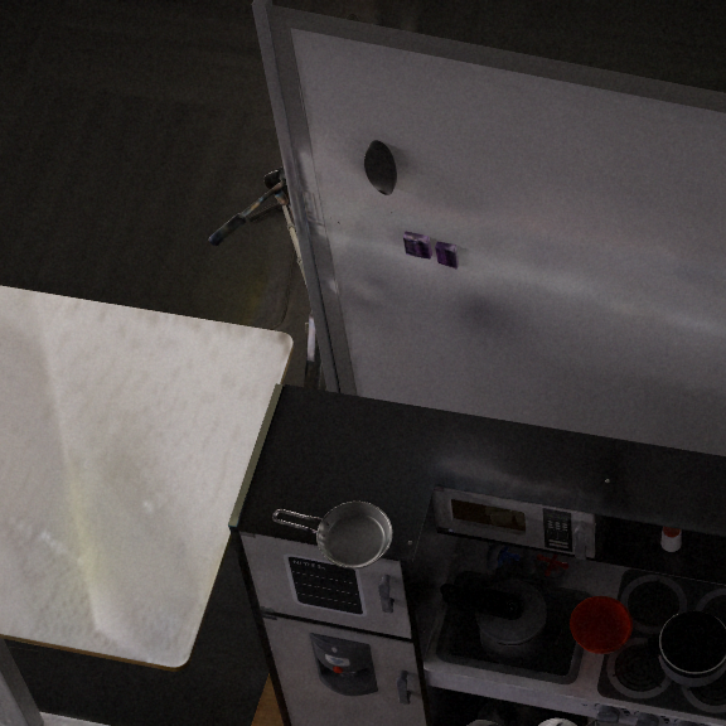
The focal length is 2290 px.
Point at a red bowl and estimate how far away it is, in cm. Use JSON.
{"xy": [599, 619], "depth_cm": 402.9}
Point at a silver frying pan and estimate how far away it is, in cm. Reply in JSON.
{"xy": [340, 533], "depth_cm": 374.3}
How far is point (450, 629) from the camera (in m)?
4.049
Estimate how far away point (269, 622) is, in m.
4.033
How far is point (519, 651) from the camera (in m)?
4.023
